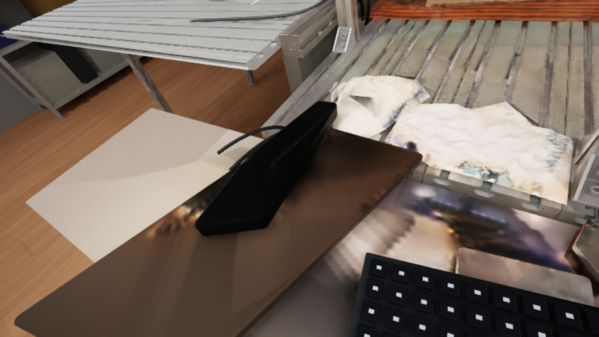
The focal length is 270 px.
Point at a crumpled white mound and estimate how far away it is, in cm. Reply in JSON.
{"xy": [389, 102], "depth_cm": 37.6}
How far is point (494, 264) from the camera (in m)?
0.233
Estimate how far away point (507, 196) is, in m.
0.271
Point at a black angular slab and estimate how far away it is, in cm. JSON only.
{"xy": [281, 167], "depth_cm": 30.7}
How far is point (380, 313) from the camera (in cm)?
21.7
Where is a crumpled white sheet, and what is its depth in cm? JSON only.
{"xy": [493, 139], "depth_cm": 31.4}
